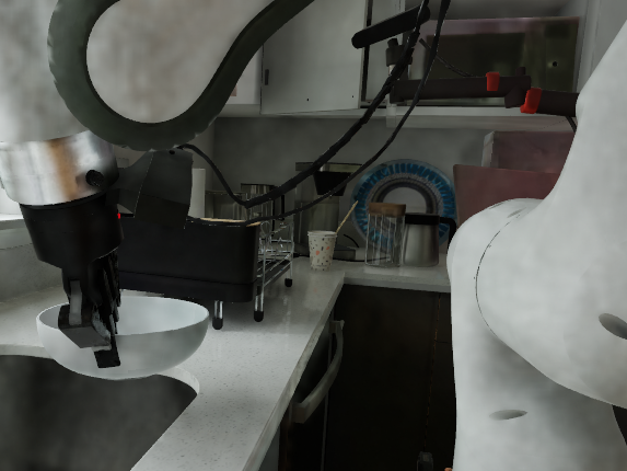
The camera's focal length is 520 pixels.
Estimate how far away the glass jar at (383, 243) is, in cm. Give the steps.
Physical size ≈ 20.7 cm
Edge pixels: (382, 268), (387, 202)
Size in the image = sqrt((387 - 382)^2 + (268 - 202)^2) = 66 px
Depth = focal length * physical size / size in the image = 520 * 20.7 / 66 = 163.1 cm
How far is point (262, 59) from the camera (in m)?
1.783
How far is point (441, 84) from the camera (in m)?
0.912
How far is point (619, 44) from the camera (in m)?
0.327
